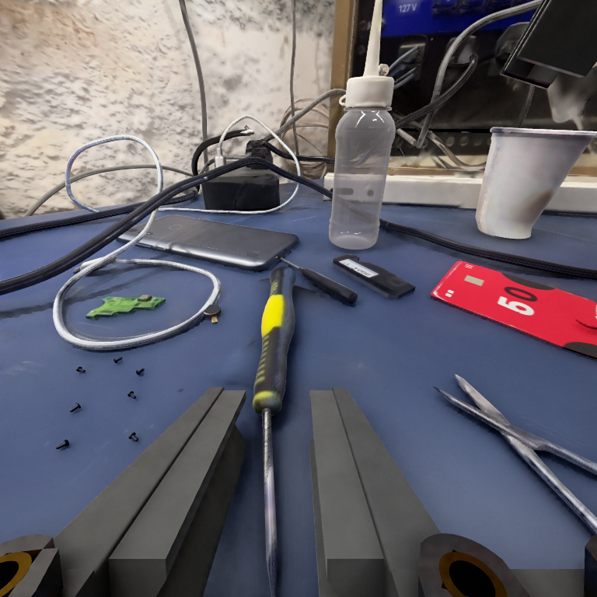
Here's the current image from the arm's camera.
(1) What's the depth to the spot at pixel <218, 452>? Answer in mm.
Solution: 60 mm
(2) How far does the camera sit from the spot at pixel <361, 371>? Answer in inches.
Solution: 4.9 in
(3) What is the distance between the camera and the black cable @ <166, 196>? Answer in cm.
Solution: 19.5 cm
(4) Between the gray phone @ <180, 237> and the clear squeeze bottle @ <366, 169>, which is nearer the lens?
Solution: the clear squeeze bottle
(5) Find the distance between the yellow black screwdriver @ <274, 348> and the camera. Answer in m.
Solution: 0.116 m
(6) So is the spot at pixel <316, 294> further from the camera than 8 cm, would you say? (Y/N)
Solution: Y
